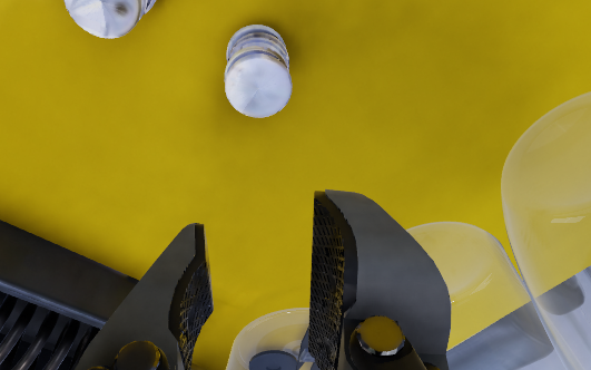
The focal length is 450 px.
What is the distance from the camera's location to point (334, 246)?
95mm

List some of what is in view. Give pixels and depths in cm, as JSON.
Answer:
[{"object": "dark coil spring", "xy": [59, 352], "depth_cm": 26.7}]

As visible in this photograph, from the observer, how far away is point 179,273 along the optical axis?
0.104 m

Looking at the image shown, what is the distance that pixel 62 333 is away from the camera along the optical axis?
0.306 m

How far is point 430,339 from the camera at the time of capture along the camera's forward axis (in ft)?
0.293

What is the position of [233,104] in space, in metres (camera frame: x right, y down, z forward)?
(-0.025, -0.032, 0.178)

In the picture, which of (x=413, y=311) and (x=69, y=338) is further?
(x=69, y=338)

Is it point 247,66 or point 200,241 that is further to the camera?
point 247,66

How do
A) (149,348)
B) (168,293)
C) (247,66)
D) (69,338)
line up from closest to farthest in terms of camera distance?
1. (149,348)
2. (168,293)
3. (247,66)
4. (69,338)

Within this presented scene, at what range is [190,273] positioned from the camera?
0.105 m

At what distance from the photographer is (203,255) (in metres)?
0.109

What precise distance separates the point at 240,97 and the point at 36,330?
255 millimetres

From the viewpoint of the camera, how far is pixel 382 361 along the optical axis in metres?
0.075

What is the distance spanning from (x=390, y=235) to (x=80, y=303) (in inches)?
8.91

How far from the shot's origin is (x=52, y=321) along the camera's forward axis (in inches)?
10.76

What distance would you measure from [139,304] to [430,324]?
60 millimetres

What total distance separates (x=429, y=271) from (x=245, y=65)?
0.111m

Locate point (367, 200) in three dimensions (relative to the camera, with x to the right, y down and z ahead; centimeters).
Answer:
(1.5, 0.3, 9.8)
